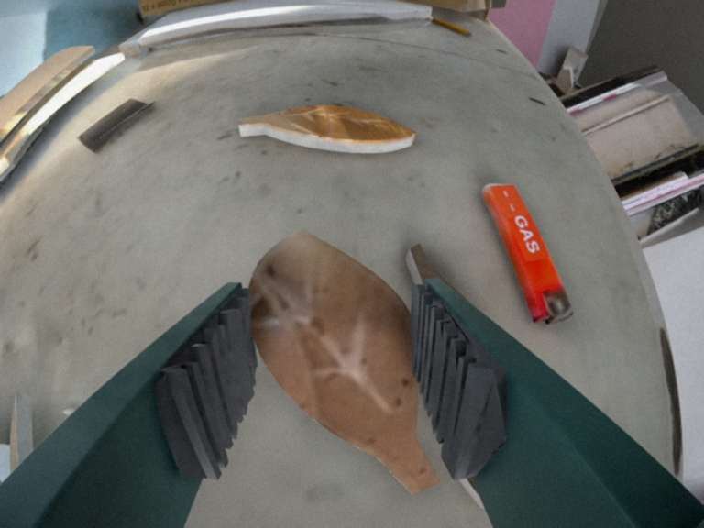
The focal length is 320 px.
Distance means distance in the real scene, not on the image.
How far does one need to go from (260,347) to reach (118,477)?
51 millimetres

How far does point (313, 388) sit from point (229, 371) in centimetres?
2.5

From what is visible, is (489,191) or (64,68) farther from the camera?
(64,68)

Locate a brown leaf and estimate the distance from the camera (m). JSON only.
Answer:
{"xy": [304, 332], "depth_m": 0.076}

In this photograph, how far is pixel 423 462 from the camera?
75 millimetres

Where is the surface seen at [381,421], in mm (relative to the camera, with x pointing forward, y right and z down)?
(75, 8, 41)

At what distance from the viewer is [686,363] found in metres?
0.595

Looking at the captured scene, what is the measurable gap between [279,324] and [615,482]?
0.072 metres

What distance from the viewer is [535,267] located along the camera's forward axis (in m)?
0.136

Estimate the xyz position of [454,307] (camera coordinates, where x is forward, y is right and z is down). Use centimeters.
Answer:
(5.9, 2.0, 0.9)

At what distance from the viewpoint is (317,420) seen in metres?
0.073

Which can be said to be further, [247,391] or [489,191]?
[489,191]

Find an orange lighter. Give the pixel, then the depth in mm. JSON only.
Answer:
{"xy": [535, 278], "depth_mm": 133}

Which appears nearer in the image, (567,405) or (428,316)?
(567,405)

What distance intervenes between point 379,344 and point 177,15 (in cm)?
57.3

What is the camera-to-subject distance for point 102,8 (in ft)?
1.153

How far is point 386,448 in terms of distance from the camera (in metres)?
0.074

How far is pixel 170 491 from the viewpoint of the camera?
1.24 inches

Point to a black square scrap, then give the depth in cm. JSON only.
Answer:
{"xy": [122, 113], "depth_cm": 21.9}

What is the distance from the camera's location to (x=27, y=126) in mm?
160
